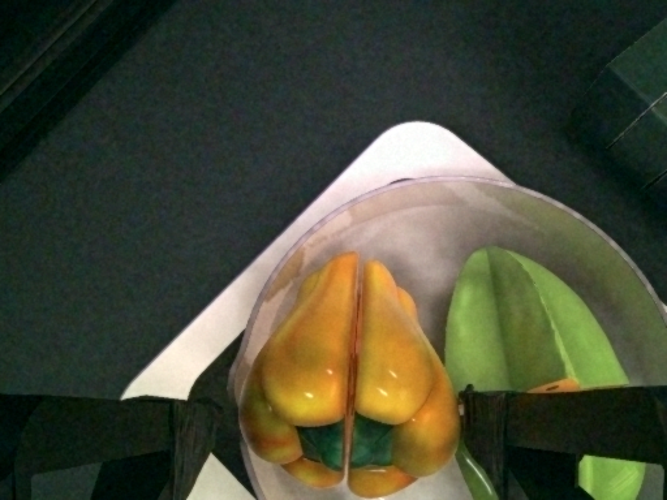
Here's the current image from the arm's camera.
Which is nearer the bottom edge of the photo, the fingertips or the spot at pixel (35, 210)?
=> the fingertips
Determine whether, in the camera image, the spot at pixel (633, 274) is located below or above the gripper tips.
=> above
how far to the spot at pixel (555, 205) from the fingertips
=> 8.1 cm
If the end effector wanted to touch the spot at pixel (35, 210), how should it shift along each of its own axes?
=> left by 12.3 cm / up by 4.6 cm / forward by 9.3 cm
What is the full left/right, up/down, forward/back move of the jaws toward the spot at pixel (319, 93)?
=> left by 0.8 cm / up by 9.5 cm / forward by 11.4 cm
